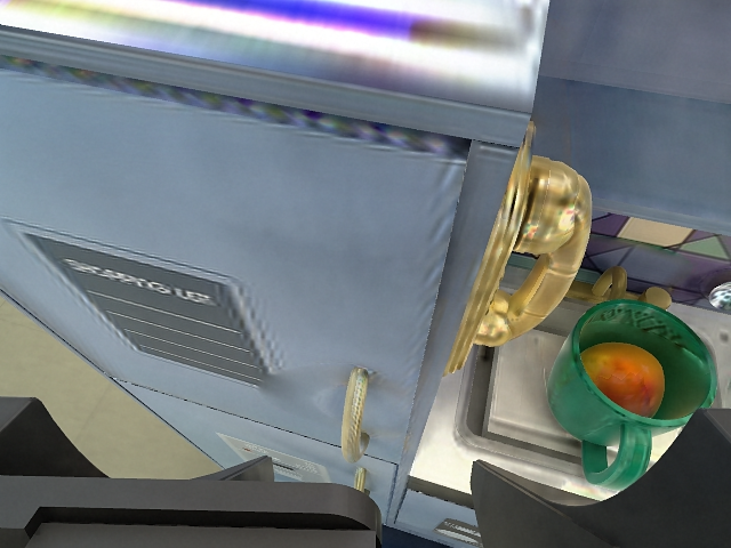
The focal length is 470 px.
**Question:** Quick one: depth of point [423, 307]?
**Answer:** Approx. 15.7 cm.

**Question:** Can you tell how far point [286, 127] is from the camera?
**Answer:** Approx. 10.9 cm.

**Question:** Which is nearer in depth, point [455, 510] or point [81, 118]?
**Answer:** Point [81, 118].

